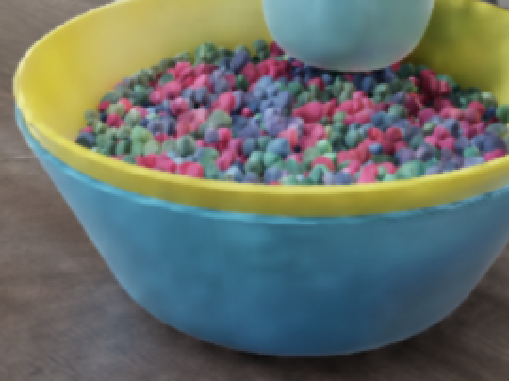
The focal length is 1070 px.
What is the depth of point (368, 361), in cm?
31.8
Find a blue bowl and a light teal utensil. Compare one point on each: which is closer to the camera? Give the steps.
Blue bowl: pixel (229, 293), depth ≈ 28.9 cm
Light teal utensil: pixel (364, 25), depth ≈ 34.6 cm
Compare the depths: 28.9 < 34.6
Closer to the camera: blue bowl
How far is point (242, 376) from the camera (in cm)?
31.3
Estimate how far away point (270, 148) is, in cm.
33.1
